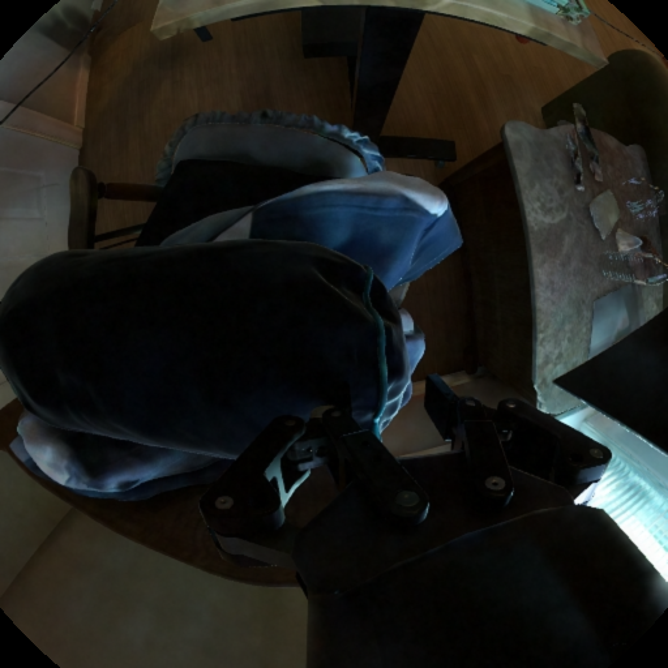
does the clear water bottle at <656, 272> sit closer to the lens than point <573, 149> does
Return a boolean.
True
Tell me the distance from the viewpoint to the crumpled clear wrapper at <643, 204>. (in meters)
0.369 metres
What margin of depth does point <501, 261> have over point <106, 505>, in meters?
0.463 metres
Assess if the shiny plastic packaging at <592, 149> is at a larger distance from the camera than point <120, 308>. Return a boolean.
True
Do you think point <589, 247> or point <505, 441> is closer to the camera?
Point <505, 441>
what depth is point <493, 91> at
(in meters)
0.806 metres
